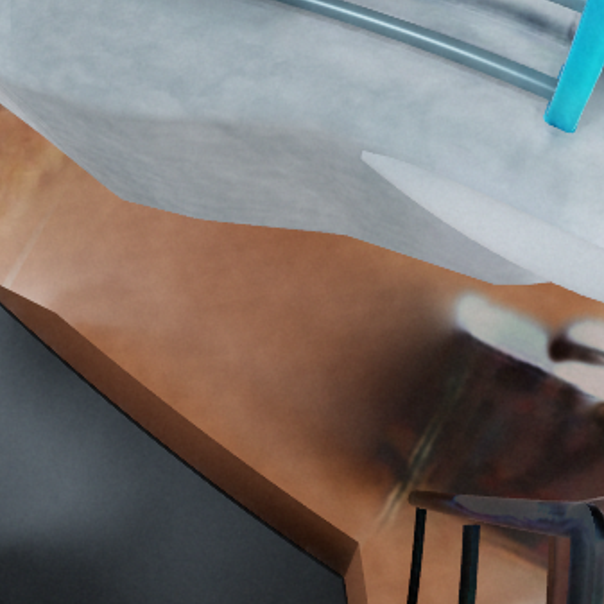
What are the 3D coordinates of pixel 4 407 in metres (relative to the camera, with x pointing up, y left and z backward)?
(-0.107, 0.274, -0.523)

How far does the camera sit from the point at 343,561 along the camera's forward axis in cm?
50.2

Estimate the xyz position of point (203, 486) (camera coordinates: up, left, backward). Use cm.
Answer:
(-15.2, 7.6, -48.1)

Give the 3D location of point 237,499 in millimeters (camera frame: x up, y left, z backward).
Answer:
(-162, 48, -483)

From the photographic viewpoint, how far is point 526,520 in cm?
32.7

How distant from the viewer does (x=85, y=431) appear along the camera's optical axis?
507 mm

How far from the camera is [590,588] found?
0.829 feet

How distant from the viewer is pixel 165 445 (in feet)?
1.629

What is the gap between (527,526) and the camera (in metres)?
0.326

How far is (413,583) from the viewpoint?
0.620 m

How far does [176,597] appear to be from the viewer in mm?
459

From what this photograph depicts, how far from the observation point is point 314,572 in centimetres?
45.1
